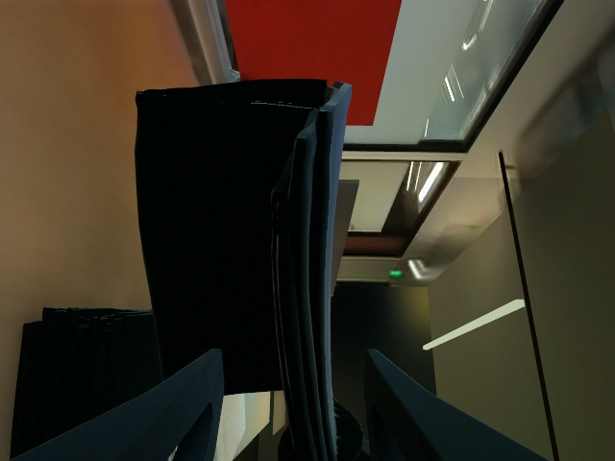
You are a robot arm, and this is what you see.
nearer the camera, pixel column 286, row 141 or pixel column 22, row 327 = pixel column 286, row 141
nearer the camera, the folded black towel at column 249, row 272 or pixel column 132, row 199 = the folded black towel at column 249, row 272
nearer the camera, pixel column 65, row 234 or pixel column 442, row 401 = pixel column 442, row 401
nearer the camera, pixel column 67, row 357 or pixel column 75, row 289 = pixel column 67, row 357
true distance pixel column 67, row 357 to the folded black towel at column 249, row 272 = 23.5 cm
